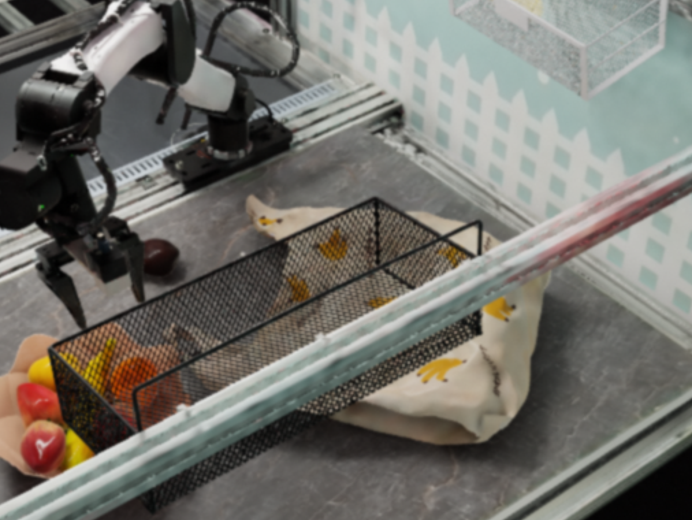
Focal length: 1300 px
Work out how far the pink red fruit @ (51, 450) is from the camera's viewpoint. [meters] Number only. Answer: 1.43
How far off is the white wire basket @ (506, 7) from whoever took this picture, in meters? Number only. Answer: 1.58
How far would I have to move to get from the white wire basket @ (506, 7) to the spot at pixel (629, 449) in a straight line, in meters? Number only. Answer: 0.55
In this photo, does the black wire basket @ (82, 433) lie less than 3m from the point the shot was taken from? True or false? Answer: true
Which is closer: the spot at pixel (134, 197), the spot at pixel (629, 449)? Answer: spot at pixel (629, 449)
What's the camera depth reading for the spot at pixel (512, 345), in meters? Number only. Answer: 1.59
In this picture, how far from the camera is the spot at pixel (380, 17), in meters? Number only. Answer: 2.07
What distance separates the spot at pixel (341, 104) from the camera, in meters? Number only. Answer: 2.11
